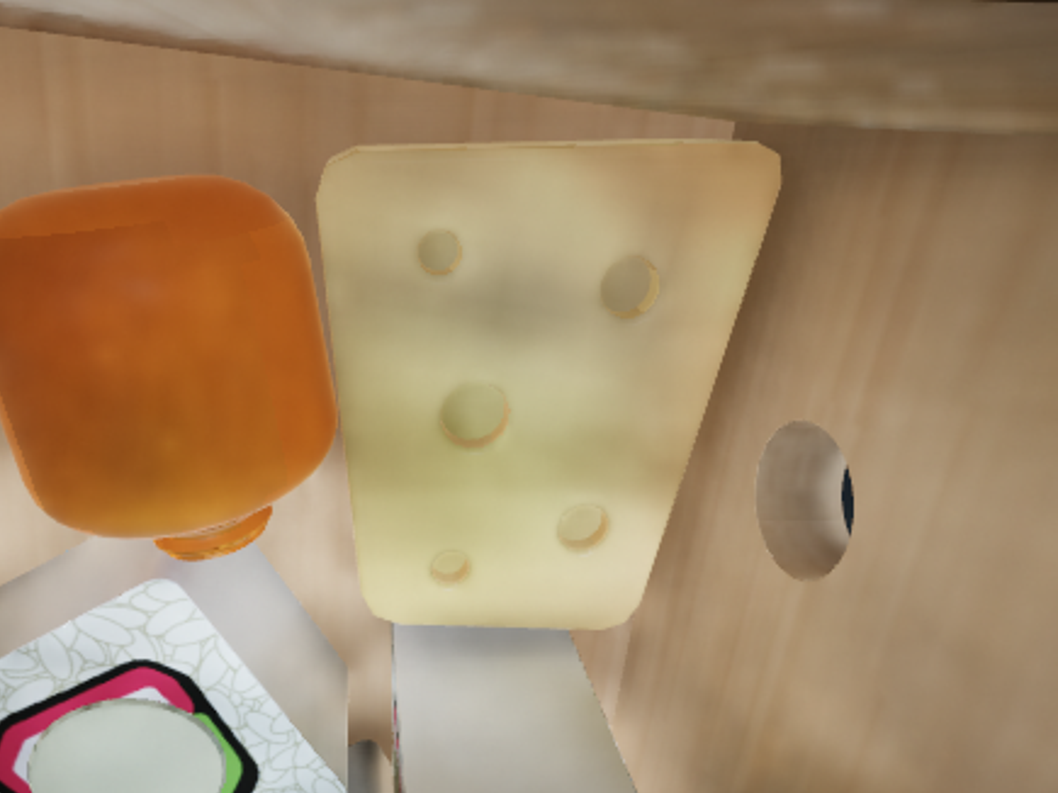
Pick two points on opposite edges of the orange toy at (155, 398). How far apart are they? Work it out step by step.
Physical size ≈ 3.6 cm
Edge pixels: (115, 182), (186, 561)
Size in pixels = √((186 − 115)² + (561 − 182)²) = 386 px
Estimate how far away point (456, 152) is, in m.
0.065
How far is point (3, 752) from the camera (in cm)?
7.6
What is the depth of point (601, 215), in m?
0.069
